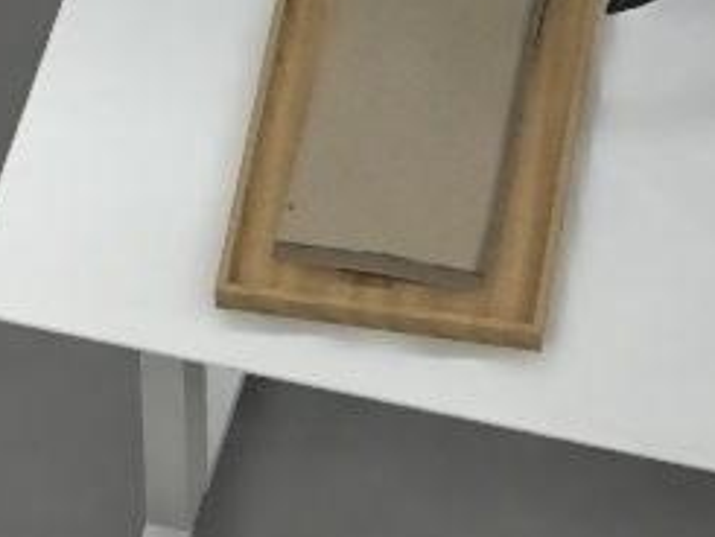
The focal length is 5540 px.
the wooden tray at (477,331) depth estimate	4.34 m.
the tan towel at (462,80) distance from viewpoint	4.48 m.
straight-line distance the spot at pixel (234,474) to the spot at pixel (608,4)	0.93 m.
the spot at pixel (223,465) z-depth	5.23 m.
the spot at pixel (234,474) z distance from camera	5.22 m.
estimated depth of the spot at pixel (608,4)	4.45 m.
spatial distance the tan towel at (462,80) to the spot at pixel (226,255)	0.26 m.
